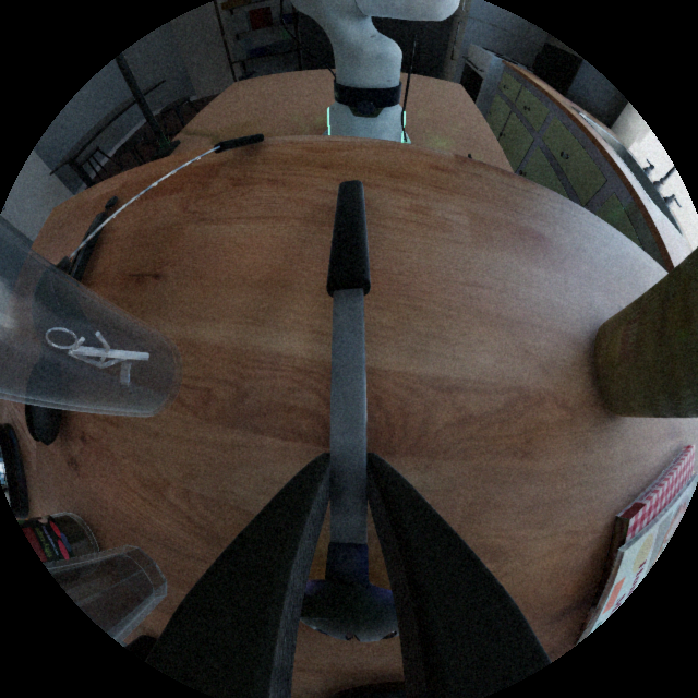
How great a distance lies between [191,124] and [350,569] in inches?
41.07

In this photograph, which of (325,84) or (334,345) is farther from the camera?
(325,84)

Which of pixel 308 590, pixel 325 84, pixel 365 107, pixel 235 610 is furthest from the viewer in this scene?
pixel 325 84

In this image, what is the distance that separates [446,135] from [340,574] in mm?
723

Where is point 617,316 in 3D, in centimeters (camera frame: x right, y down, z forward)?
(22.7, -2.7, 13.1)

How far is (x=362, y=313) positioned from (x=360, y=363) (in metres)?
0.021

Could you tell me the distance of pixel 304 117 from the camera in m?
0.452

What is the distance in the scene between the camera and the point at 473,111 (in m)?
0.483

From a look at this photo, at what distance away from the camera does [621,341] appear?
119 mm

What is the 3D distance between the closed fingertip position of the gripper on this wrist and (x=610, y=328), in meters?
0.235

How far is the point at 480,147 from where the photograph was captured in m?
0.422

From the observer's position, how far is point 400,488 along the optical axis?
0.062 metres

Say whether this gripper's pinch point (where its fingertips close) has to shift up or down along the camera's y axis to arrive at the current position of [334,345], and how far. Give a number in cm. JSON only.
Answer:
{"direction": "up", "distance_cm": 4.7}

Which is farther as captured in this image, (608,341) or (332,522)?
(608,341)

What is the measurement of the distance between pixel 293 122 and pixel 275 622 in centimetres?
73.9

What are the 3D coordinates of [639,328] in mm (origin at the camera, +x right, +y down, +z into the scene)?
(209, -15, 99)

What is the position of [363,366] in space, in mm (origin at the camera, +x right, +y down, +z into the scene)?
(5, 6, 92)

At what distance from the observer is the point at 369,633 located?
58mm

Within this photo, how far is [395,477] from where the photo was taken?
0.067m

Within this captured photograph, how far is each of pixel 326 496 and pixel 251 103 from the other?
3.191 feet

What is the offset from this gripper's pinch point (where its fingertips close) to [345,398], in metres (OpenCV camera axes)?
(-0.001, -0.028, 0.003)

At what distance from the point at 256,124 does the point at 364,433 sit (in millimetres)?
747

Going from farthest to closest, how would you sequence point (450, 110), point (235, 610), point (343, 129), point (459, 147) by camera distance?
point (450, 110) → point (459, 147) → point (343, 129) → point (235, 610)

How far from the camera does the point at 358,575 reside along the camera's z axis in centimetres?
6.4

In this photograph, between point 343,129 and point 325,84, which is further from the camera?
point 325,84

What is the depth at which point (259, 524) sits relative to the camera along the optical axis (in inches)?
1.81

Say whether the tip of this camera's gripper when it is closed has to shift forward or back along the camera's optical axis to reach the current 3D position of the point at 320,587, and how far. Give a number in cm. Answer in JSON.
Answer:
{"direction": "back", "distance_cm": 2.6}
